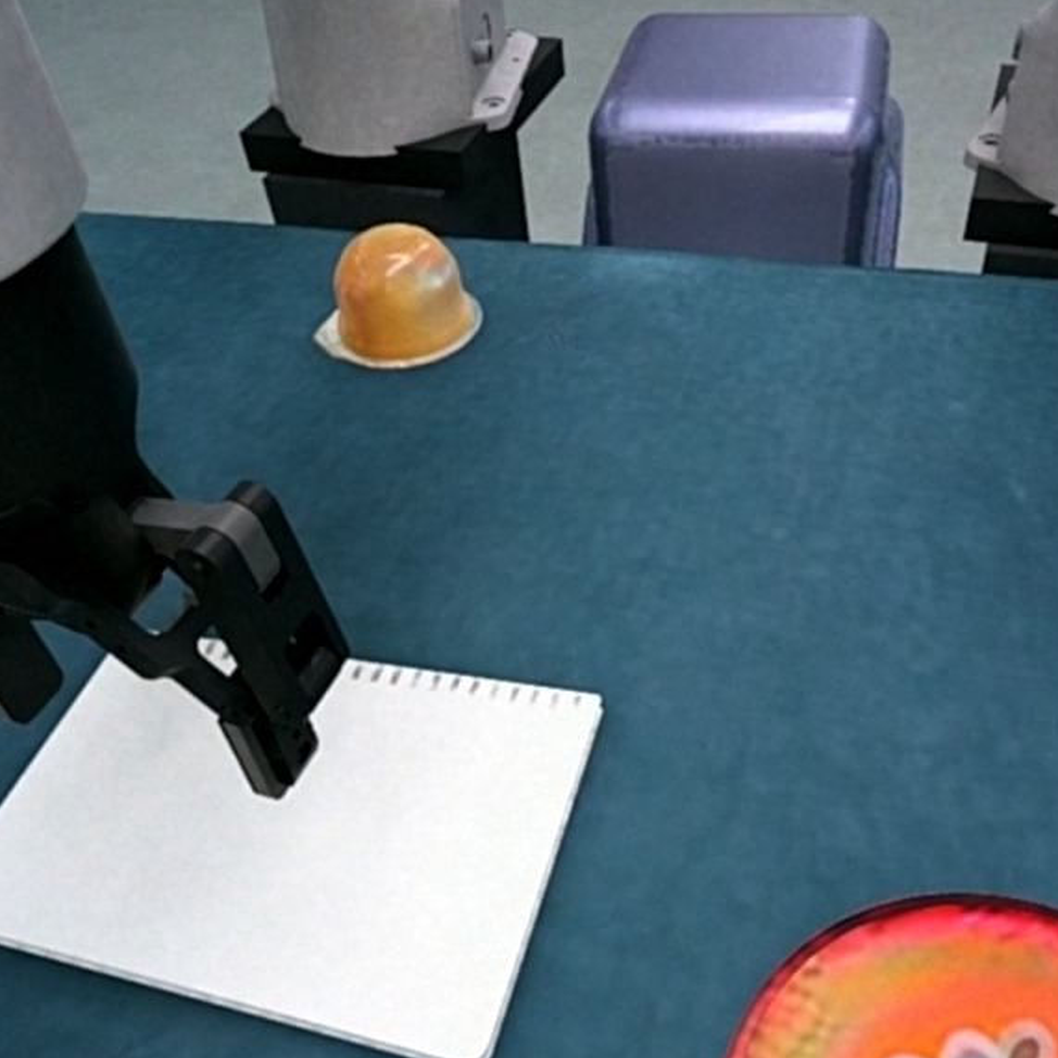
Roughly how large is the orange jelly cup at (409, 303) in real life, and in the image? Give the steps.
Real span: about 8.3 cm
Edges: (335, 278), (479, 327)
Span in pixels = sqrt((479 - 335)^2 + (327 - 278)^2) = 152 px
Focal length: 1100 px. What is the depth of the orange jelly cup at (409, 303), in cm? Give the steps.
Depth = focal length * real span / span in pixels = 1100 * 8.3 / 152 = 60.1 cm
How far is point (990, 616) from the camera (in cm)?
46.3
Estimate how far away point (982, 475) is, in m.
0.523
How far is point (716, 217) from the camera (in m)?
0.793
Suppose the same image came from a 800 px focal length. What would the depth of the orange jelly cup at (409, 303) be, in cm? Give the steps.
Depth = focal length * real span / span in pixels = 800 * 8.3 / 152 = 43.7 cm
